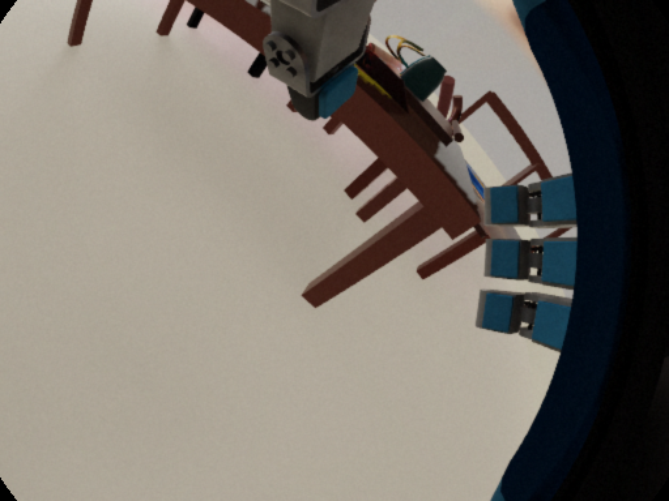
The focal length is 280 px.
> Need depth of the brown wooden tray at x=386, y=73 from the camera. In centimetres, please. No need to be exact. Number only.
43
> what is distance of the dark teal cup at x=417, y=77 to the camera
In centimetres, please. No need to be exact. Number only.
48
> Which would the camera see as farther away: the spot at pixel x=595, y=228 or the spot at pixel x=572, y=208?
spot at pixel x=572, y=208
> Hey, which is nearer the camera, the spot at pixel x=280, y=31 or the spot at pixel x=520, y=215?
spot at pixel x=280, y=31
> How far off is the spot at pixel x=290, y=82 from whoever took this picture? In centimetres, please. No need to be exact. Number only.
8
> camera-to-spot at pixel x=434, y=68 minus camera-to-spot at pixel x=565, y=312? In centimetres, please. No need to be exact. Number only.
36
